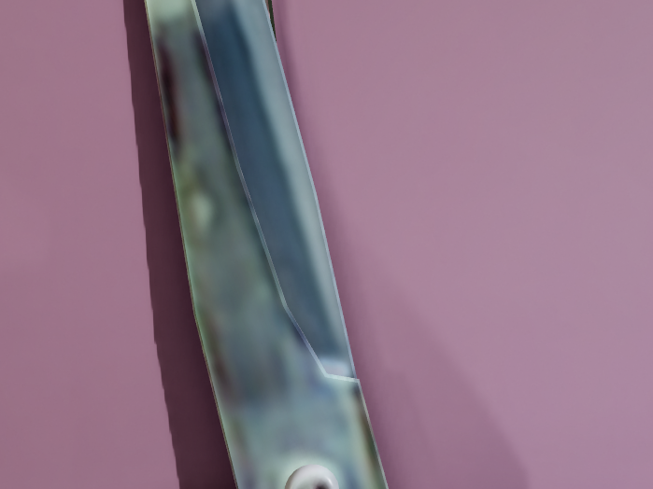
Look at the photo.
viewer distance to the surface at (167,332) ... 3.4 inches
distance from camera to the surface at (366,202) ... 3.4 inches
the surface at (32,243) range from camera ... 3.4 inches
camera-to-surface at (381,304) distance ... 3.4 inches
